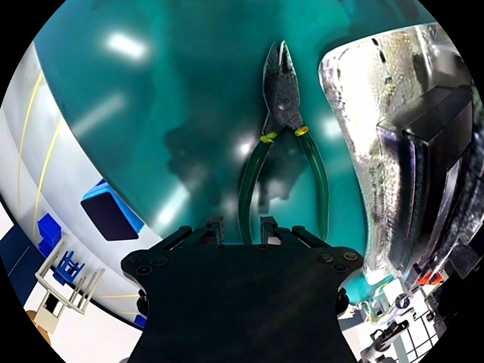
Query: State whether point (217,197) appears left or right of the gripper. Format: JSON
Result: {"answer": "left"}
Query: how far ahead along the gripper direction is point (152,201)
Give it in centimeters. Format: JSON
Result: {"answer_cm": 1.2}
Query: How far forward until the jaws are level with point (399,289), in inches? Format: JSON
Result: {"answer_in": 2.3}
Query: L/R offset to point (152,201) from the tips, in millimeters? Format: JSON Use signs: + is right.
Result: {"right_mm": -76}
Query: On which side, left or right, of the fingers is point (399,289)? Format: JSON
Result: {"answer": "right"}
